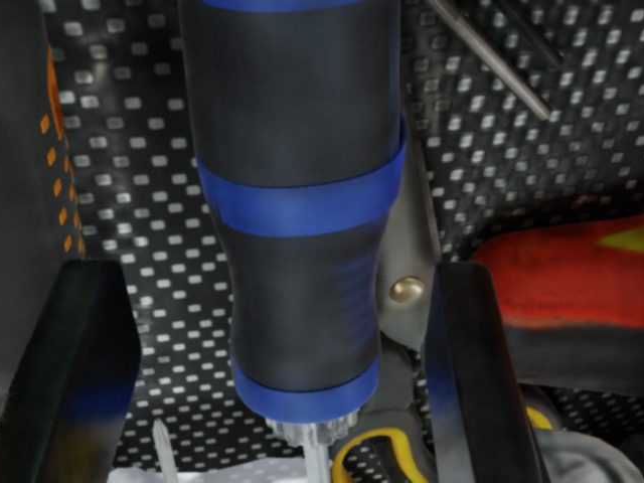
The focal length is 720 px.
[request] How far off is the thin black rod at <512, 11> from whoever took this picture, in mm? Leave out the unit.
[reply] 134
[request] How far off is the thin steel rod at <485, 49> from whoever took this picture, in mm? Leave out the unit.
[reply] 139
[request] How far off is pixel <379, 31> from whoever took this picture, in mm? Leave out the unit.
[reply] 104
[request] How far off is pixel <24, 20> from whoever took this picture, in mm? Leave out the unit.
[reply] 105
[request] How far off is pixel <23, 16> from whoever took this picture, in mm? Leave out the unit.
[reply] 105
